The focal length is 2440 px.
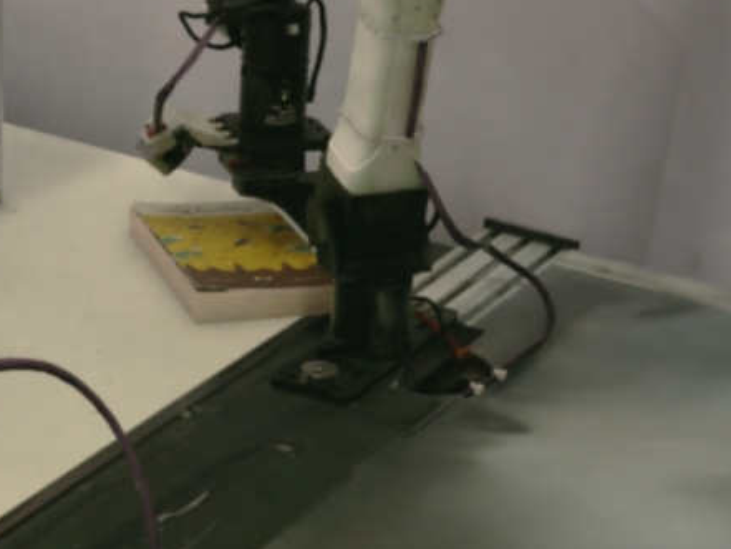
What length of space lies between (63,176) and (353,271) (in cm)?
45.9

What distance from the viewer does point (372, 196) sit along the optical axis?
1.863 metres

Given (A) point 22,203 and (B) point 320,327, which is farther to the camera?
(A) point 22,203

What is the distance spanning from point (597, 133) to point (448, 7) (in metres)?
0.174

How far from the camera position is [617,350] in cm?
197.3

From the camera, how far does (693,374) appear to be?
6.373ft

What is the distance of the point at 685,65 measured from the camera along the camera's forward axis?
2.076 m

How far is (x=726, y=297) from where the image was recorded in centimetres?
208.9

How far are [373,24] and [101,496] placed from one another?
0.404m

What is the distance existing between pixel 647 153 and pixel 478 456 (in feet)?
1.452

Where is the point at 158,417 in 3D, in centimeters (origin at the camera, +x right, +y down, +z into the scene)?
(-15.4, 10.6, 181.9)

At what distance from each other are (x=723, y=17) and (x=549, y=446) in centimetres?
44.9

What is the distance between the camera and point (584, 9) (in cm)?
210.3

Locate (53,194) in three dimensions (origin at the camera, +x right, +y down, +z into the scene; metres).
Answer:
(-0.281, -0.072, 2.201)

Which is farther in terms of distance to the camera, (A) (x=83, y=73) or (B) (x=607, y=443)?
(A) (x=83, y=73)

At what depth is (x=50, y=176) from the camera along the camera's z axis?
224.1 centimetres

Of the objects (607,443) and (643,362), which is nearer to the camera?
(607,443)

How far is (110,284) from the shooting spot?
202.7 centimetres

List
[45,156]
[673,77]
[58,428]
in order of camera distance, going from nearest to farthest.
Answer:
[58,428], [673,77], [45,156]

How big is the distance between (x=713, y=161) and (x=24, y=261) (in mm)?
593

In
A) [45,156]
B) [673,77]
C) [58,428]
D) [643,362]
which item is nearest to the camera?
[58,428]

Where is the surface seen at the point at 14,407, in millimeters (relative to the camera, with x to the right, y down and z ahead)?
(-260, 98, 1809)

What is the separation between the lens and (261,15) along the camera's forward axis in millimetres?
2002
